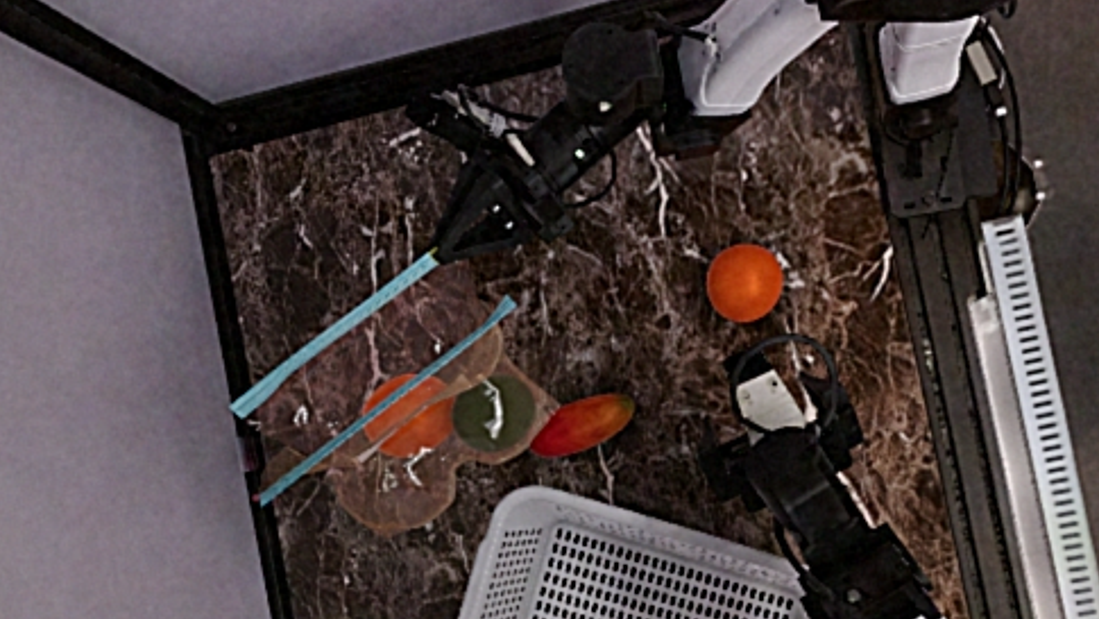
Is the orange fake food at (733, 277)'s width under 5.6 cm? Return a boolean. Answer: False
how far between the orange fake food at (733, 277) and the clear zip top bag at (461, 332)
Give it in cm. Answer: About 26.5 cm
